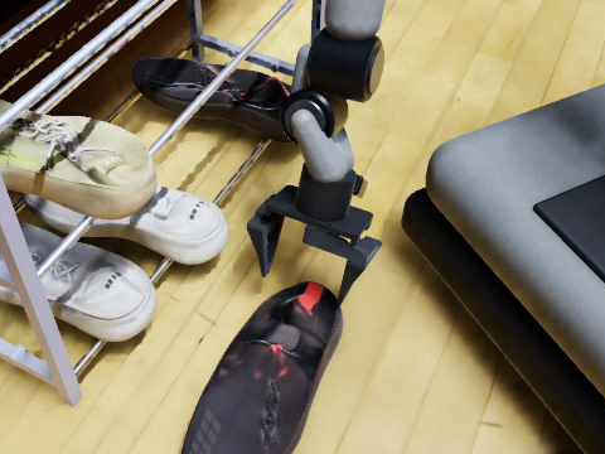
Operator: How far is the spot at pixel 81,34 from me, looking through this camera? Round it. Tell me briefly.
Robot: 48 in, roughly.
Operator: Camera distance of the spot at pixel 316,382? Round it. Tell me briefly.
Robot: 31 in.
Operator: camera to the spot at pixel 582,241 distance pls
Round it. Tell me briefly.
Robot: Estimated at 27 in.
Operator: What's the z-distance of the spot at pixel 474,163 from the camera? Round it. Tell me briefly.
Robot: Depth: 30 in.
